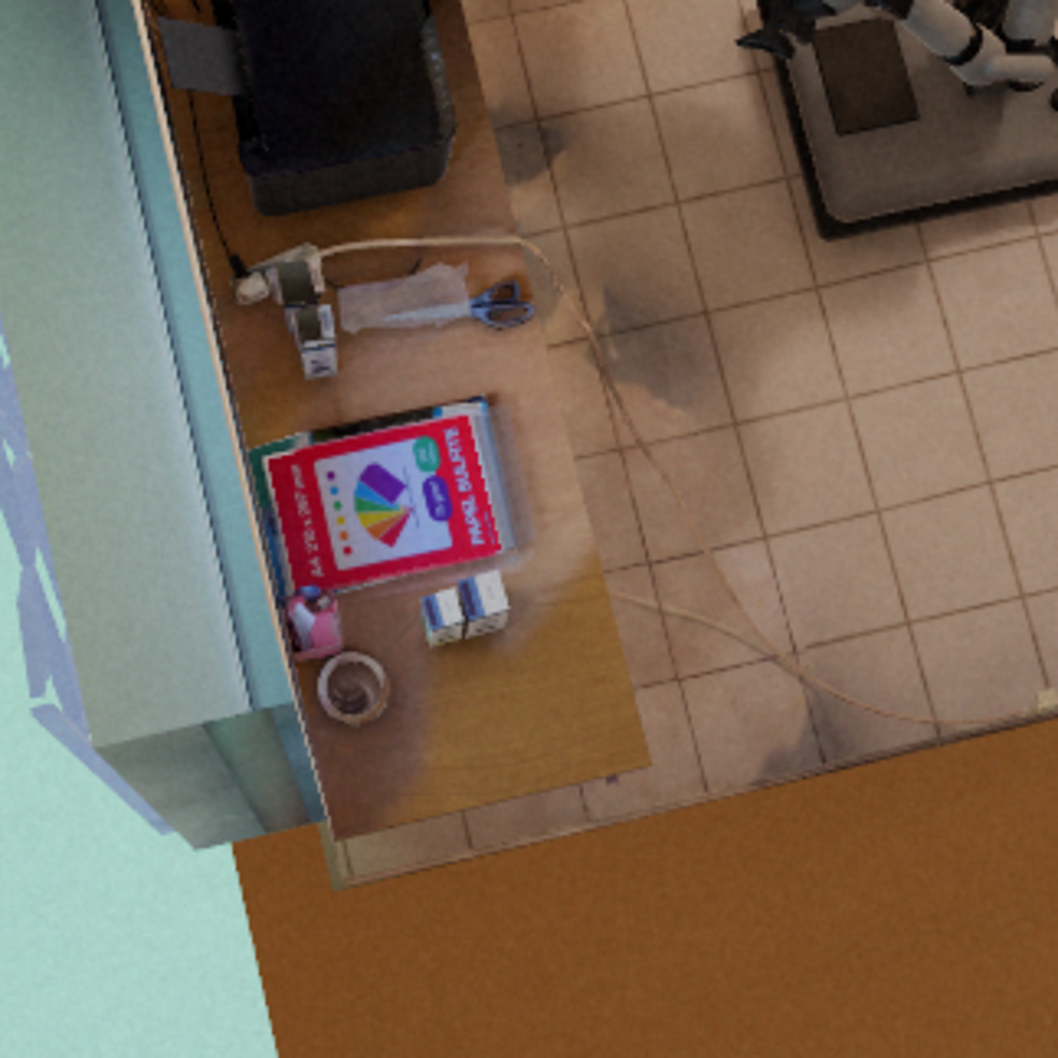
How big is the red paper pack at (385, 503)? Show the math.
True span ≈ 35.4 cm
Endpoints: (278, 527), (523, 474)
Span in pixels = √((523 − 278)² + (527 − 474)²) = 251 px
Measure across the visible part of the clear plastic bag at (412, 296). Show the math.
True span ≈ 18.3 cm
Endpoints: (340, 302), (468, 292)
Span in pixels = √((468 − 340)² + (302 − 292)²) = 128 px
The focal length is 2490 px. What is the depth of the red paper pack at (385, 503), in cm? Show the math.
Depth = focal length × true span ÷ span in pixels = 2490 × 35.4 ÷ 251 = 351.2 cm
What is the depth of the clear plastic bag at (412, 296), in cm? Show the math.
Depth = focal length × true span ÷ span in pixels = 2490 × 18.3 ÷ 128 = 356.0 cm
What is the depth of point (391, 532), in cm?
350.3
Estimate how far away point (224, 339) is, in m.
3.57
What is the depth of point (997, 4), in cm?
413.6
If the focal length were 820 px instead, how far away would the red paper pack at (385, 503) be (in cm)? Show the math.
Depth = focal length × true span ÷ span in pixels = 820 × 35.4 ÷ 251 = 115.6 cm
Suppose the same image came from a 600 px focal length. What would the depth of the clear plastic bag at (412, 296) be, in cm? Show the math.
Depth = focal length × true span ÷ span in pixels = 600 × 18.3 ÷ 128 = 85.8 cm
